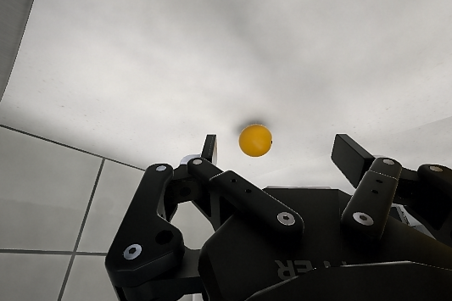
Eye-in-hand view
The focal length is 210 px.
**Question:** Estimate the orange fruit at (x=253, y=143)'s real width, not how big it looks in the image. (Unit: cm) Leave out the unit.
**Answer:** 5.9

